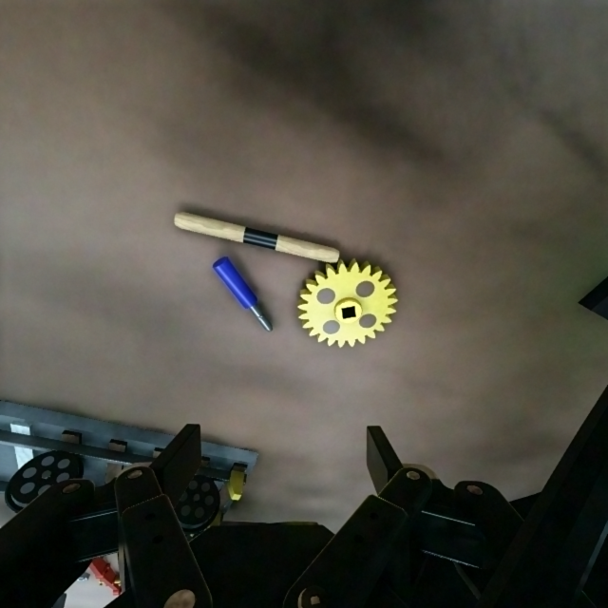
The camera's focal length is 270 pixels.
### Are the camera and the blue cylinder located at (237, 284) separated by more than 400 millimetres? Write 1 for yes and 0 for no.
0

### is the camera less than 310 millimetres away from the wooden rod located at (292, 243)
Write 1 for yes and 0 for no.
1

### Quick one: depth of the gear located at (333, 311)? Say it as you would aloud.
Two hundred ten millimetres

